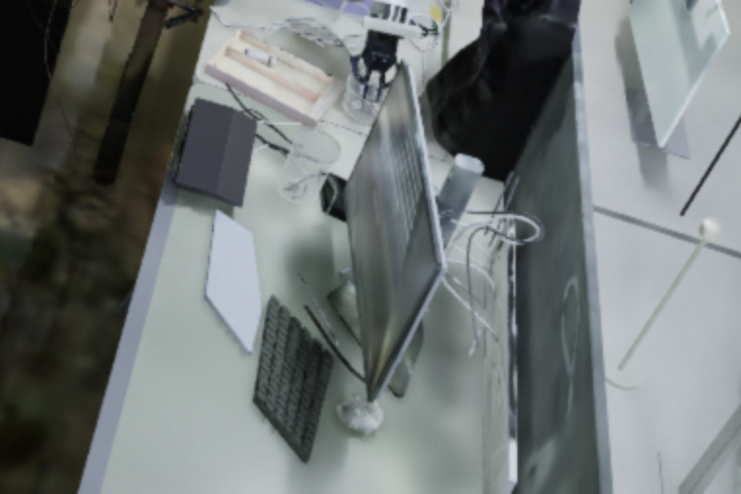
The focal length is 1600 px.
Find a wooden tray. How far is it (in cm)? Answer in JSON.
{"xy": [302, 88], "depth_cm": 373.9}
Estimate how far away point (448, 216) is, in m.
3.064
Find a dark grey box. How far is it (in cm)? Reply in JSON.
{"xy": [216, 166], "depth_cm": 337.1}
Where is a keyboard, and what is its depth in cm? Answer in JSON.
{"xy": [294, 351], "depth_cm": 306.6}
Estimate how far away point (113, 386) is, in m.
2.888
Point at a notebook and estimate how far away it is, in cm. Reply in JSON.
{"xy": [244, 310], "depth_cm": 312.3}
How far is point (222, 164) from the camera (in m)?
3.381
